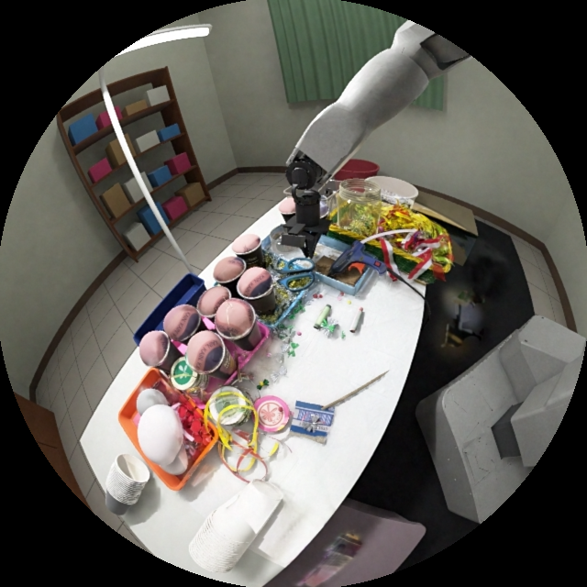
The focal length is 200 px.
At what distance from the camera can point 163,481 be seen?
20.8cm

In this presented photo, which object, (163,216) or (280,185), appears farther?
(280,185)

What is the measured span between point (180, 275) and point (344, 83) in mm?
1974

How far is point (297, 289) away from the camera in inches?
17.88

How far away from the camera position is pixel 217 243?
136.7 cm

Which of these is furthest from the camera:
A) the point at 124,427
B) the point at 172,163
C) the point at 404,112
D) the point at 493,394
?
the point at 172,163

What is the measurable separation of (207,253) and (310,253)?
104.2 cm

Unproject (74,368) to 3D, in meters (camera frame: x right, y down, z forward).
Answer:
(-1.665, 0.569, 0.832)

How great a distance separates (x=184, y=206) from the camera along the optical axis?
171.4 cm

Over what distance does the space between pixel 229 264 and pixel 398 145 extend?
181.9 centimetres

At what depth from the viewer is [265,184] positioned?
1955 millimetres

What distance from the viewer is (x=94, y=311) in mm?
1169

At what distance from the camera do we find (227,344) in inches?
16.56

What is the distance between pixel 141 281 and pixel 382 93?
5.598 feet

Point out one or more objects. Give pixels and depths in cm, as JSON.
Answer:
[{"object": "blue hot glue gun", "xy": [343, 261], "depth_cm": 46.7}, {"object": "pink domed cup", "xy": [222, 364], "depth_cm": 31.5}]

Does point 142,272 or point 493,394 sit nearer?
point 493,394

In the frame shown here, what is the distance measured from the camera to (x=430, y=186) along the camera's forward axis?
138.5 centimetres

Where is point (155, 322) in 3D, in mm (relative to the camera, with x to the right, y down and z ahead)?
(-379, 79, 471)
